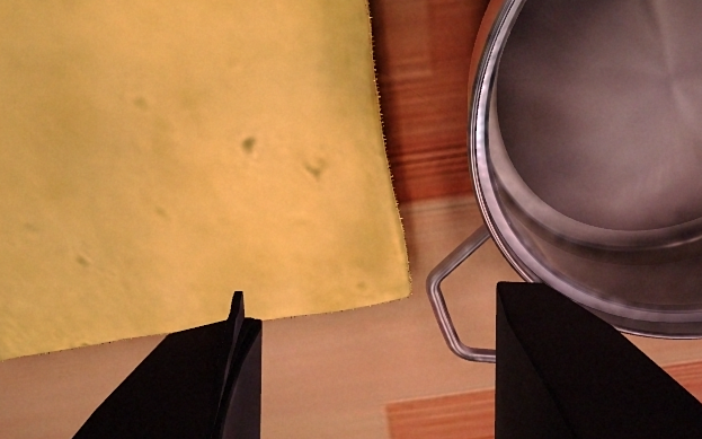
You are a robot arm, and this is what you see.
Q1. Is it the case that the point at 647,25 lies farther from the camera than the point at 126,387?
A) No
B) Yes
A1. B)

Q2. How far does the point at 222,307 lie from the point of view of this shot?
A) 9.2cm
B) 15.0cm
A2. B)

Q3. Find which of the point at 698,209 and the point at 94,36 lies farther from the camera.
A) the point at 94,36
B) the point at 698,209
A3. B)

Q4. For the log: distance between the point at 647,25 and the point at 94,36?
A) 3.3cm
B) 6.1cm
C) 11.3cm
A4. C)

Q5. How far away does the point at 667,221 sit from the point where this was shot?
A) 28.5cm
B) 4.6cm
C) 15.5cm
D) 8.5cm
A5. C)

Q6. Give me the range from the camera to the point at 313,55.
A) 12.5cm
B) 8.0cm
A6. A)

